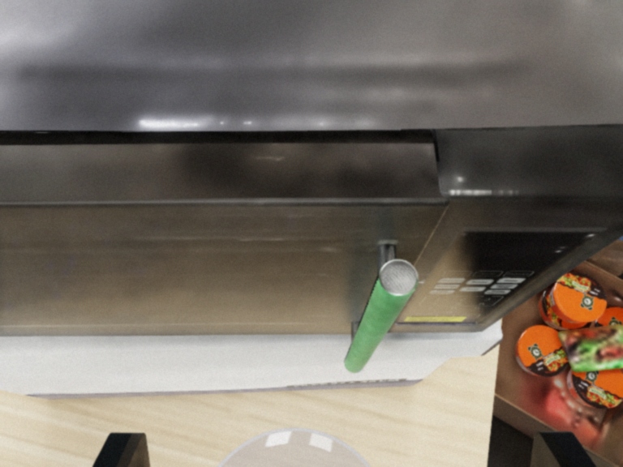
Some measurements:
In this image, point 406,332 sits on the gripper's right.
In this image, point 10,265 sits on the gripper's left.
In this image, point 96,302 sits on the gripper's left.
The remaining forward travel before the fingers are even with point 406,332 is twenty-six centimetres.
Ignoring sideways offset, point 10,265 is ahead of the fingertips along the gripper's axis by twelve centimetres.
